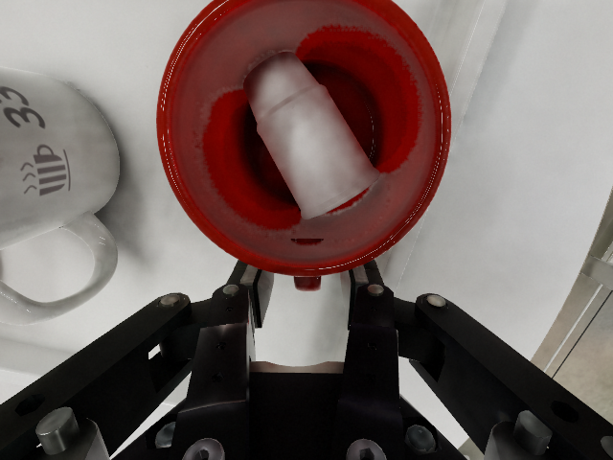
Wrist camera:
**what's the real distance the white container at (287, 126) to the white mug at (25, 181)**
Roughly 0.106 meters.

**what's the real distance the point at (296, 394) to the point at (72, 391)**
Roughly 0.050 meters.

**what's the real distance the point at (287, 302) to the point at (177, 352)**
Roughly 0.111 meters.

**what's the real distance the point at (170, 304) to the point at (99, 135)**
Roughly 0.118 meters.

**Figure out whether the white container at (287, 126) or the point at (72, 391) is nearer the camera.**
The point at (72, 391).

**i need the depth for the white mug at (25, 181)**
Roughly 0.123 meters.

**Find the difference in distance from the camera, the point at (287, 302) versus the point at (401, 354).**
Roughly 0.106 meters.

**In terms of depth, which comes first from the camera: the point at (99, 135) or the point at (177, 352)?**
The point at (177, 352).

